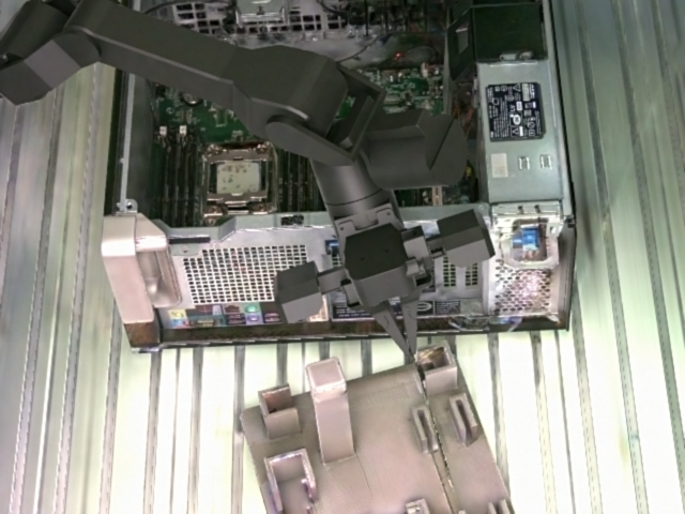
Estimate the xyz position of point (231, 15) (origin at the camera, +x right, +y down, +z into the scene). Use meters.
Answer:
(-0.117, -0.255, 1.802)

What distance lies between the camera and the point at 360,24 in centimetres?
175.8

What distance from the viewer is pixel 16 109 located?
181.1 centimetres

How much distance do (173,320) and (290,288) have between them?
0.745 feet

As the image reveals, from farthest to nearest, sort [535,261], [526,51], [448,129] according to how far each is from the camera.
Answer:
[526,51] → [535,261] → [448,129]

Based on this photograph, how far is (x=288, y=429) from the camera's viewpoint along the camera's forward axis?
1551mm

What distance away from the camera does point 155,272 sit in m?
1.582

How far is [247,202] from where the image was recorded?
5.533ft

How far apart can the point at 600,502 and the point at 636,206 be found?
0.326 meters

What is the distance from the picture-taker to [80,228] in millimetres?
1719

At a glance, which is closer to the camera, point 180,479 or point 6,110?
point 180,479

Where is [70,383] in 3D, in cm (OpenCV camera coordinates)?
(-26.0, 12.1, 162.7)

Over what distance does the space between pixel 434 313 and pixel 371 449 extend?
5.87 inches

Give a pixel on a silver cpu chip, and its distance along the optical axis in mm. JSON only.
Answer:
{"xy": [250, 180], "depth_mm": 1695}

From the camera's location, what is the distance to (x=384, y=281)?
4.436 feet

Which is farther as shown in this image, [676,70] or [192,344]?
[676,70]

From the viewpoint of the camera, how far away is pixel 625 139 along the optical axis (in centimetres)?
173.6

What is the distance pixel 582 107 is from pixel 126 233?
53.2 cm
